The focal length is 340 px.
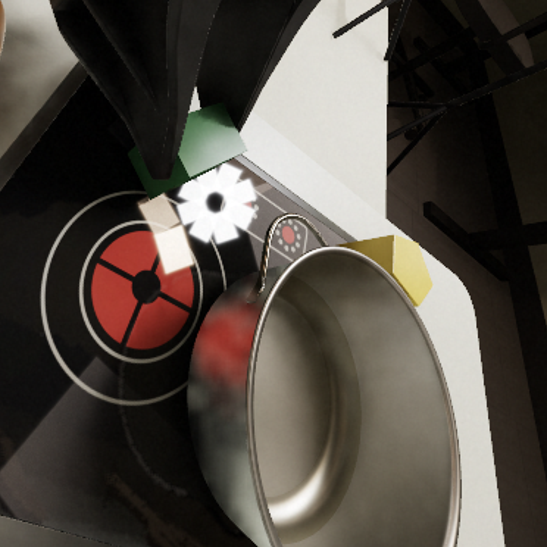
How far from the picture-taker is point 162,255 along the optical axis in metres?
0.157

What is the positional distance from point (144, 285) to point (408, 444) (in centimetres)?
14.3

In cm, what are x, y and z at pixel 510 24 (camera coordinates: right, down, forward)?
(92.7, -105.4, 150.8)

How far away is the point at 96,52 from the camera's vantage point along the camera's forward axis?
100 millimetres

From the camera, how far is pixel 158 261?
0.155m

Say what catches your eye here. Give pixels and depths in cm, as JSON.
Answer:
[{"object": "silver pot", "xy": [325, 469], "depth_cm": 21.5}, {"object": "green block", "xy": [197, 149], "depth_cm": 13.1}]

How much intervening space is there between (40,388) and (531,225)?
198.8 cm

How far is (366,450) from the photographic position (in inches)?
8.59

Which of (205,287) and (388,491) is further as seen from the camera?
(388,491)

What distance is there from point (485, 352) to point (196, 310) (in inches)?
73.53

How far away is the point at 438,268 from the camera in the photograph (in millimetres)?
364

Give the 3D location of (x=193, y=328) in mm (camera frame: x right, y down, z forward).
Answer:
(-42, 23, 167)

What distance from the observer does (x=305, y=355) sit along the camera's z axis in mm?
218

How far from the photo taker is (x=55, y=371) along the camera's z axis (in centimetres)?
12.1

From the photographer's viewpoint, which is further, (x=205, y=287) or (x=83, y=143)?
(x=205, y=287)

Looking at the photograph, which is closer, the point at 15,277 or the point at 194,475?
the point at 15,277

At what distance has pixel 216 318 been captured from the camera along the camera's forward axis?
6.06 inches
